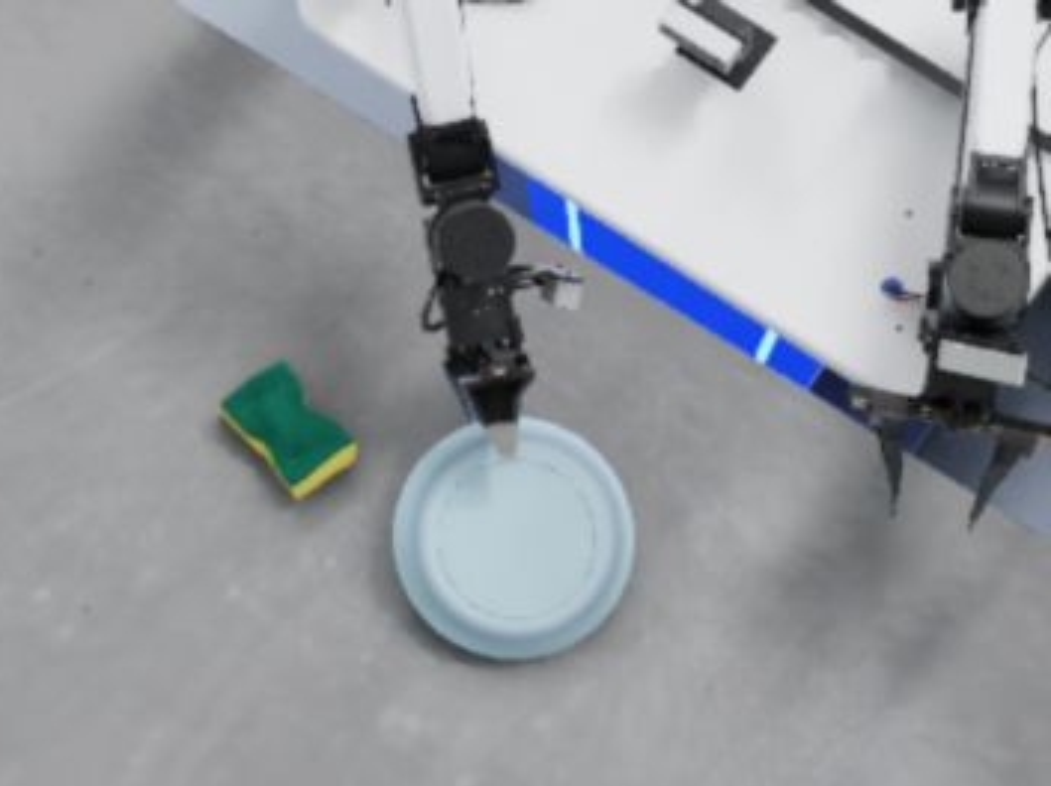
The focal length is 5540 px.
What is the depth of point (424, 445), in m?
4.58
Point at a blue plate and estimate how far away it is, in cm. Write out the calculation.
Pixel: (555, 525)
Endpoints: (393, 537), (633, 537)
Size in the image = 633 - 393 = 240 px
Physical size ≈ 19.5 cm
Depth = focal length * physical size / size in the image = 5540 * 19.5 / 240 = 450.1 cm
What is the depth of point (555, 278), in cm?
445.4
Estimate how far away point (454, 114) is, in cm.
440.2
